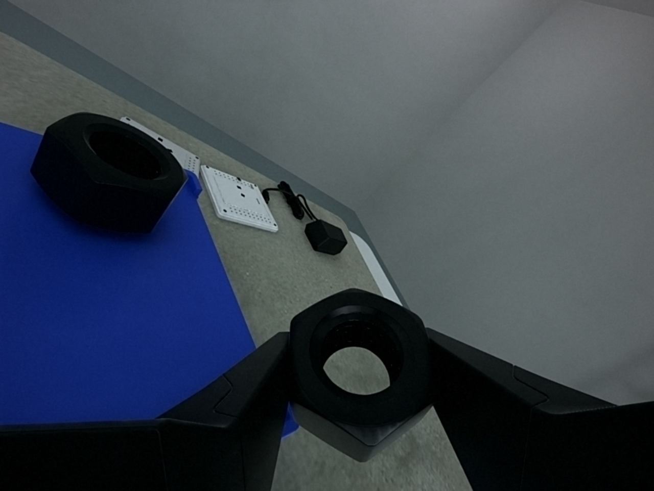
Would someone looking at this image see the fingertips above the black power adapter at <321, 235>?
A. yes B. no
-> B
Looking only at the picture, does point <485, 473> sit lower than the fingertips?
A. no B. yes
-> B
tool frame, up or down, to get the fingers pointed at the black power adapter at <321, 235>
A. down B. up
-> A
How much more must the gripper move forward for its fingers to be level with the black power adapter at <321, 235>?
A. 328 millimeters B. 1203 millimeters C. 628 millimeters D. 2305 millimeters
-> A
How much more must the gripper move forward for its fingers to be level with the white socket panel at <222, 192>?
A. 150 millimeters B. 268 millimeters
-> B
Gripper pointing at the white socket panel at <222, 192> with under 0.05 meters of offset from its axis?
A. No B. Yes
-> A
